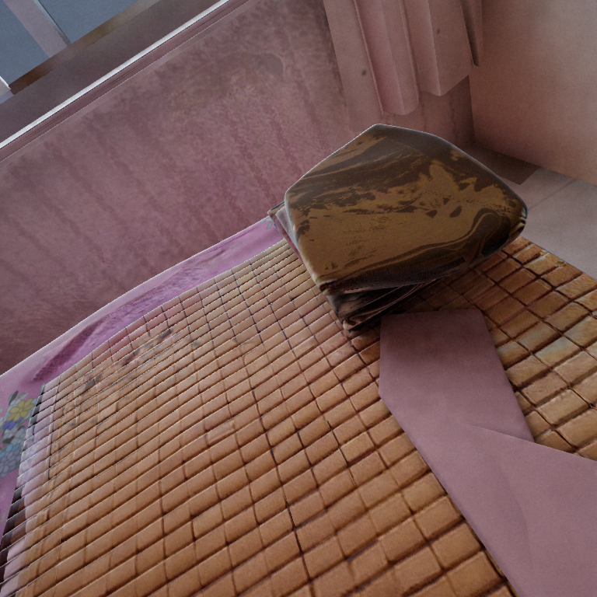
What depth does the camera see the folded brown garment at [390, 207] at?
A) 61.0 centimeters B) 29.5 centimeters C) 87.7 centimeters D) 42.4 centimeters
D
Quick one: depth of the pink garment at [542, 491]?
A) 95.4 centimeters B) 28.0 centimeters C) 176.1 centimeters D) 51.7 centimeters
B
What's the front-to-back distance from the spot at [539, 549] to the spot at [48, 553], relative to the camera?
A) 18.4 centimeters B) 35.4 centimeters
A
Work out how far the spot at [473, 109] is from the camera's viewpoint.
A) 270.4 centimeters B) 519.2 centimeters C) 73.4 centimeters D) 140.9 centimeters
D
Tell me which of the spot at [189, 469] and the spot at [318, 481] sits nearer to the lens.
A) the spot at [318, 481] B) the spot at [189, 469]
A
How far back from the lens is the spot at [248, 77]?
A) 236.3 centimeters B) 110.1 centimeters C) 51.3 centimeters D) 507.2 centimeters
B
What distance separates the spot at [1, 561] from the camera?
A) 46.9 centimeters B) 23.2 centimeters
A
